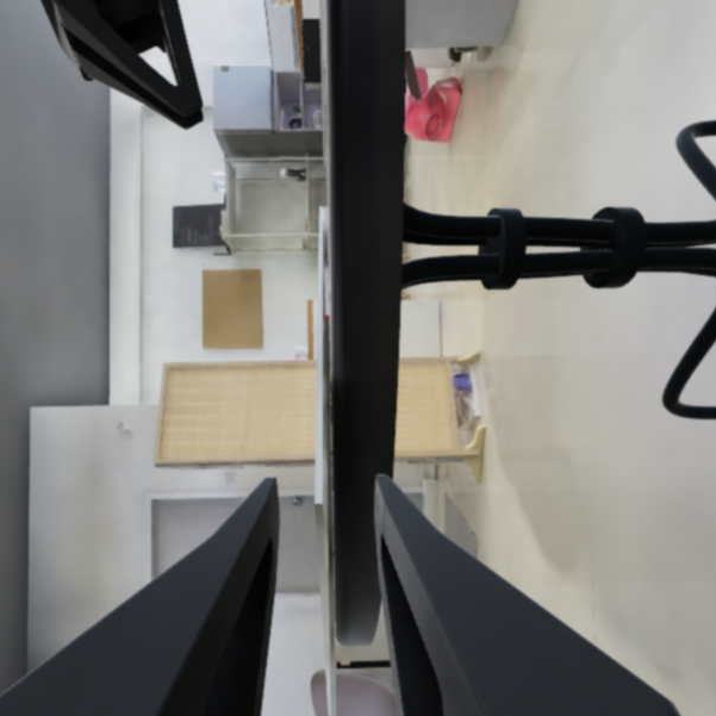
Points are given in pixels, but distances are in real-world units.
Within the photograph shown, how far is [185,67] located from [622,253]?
0.409 meters

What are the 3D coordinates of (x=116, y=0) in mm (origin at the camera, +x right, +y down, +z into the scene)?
(-136, -198, 257)

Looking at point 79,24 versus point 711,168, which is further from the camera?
point 711,168

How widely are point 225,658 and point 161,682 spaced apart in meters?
0.049

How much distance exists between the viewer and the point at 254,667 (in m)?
0.085

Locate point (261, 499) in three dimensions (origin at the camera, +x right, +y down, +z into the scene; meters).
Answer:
(-0.021, 0.031, 0.095)

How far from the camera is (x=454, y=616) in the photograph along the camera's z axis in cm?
5.6

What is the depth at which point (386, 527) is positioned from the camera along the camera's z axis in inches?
3.65

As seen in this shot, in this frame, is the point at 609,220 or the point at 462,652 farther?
the point at 609,220

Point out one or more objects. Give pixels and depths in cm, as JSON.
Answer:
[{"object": "white booklet", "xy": [319, 505], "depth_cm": 10.8}, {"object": "light wooden panel", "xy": [311, 458], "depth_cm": 205.6}]

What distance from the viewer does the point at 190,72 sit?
272 mm

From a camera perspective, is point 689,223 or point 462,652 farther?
point 689,223

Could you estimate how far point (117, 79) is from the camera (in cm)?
27.7

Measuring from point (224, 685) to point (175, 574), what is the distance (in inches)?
1.40

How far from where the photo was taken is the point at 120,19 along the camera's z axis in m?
0.264

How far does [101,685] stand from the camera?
0.044 m

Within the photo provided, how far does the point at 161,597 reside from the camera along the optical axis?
5.9 cm

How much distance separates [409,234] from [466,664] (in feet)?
1.551
